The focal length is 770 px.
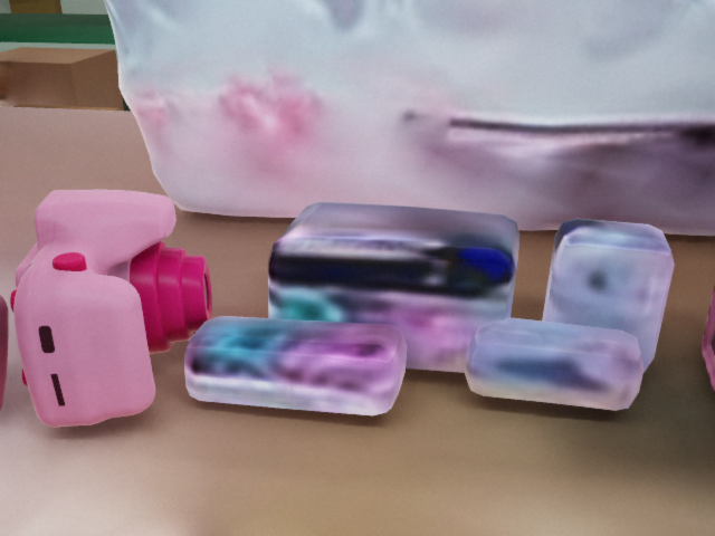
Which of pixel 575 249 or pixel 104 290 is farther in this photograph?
pixel 575 249

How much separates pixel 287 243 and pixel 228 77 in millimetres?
126

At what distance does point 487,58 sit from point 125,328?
0.603ft

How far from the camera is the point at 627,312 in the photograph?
8.83 inches

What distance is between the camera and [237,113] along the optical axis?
33.3cm

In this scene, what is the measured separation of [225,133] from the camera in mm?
338

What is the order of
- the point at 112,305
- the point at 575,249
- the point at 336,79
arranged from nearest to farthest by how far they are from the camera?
the point at 112,305
the point at 575,249
the point at 336,79

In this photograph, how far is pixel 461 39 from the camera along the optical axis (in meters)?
0.307

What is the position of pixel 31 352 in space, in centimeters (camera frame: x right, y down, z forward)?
(-8.4, 2.2, 19.7)

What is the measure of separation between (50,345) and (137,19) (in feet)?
0.588

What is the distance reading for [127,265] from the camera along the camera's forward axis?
0.225 m

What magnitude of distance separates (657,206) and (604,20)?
8.0 cm

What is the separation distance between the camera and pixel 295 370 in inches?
8.37

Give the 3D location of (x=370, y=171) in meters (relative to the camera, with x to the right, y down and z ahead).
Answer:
(0.006, -0.042, 0.333)

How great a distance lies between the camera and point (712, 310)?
0.788 feet

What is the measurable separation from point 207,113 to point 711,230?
0.224 metres

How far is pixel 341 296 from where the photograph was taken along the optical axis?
0.752ft

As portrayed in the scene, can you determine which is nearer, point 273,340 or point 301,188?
point 273,340

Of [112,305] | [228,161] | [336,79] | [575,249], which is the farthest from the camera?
[228,161]

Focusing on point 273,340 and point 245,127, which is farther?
point 245,127

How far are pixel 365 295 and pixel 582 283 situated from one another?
0.207ft

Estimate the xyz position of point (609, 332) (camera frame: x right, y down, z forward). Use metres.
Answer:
(0.071, 0.018, 0.218)

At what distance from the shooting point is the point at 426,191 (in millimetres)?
334
